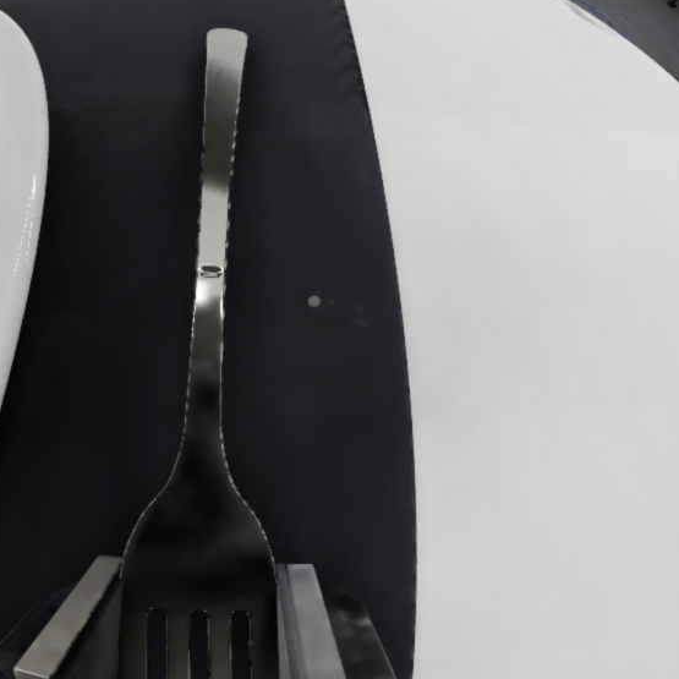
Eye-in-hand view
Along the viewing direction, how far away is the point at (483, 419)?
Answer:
4.0 inches
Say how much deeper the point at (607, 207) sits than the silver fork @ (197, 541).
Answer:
2.4 inches
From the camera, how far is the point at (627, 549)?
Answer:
3.9 inches
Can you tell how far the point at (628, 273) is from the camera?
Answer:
4.8 inches
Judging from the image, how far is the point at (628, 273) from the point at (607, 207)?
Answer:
0.9 inches
